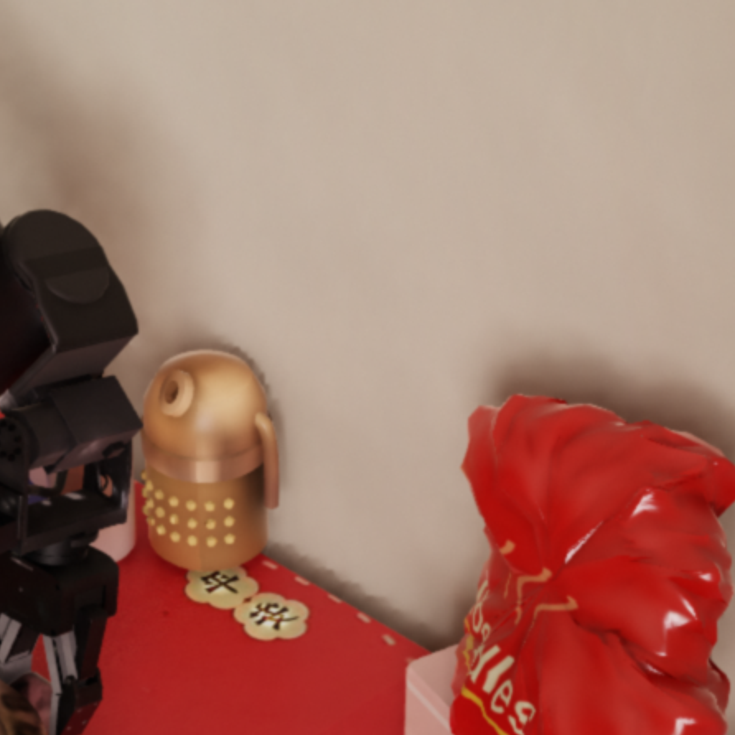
depth at the red noodle bag at 608,605	4.6 ft
depth at the golden-brown container at 205,526	5.9 ft
depth at the surface at 248,317	5.9 ft
depth at the surface at 376,10	5.1 ft
depth at the surface at 603,83	4.7 ft
depth at the surface at 315,724	5.5 ft
depth of the surface at 205,215	5.8 ft
Distance (the golden-brown container at 205,526, the red noodle bag at 608,605)	1.6 ft
